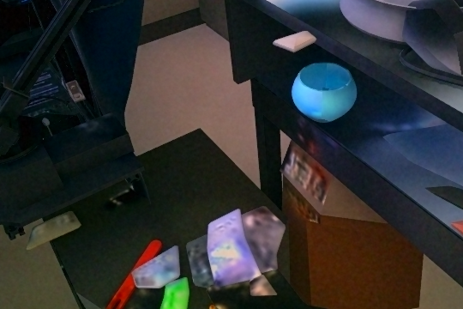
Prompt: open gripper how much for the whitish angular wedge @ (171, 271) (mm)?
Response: around 90mm

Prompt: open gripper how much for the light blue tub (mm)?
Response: around 103mm

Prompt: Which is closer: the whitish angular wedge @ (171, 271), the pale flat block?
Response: the pale flat block

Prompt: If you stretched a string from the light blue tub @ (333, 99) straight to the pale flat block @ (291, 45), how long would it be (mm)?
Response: around 206mm

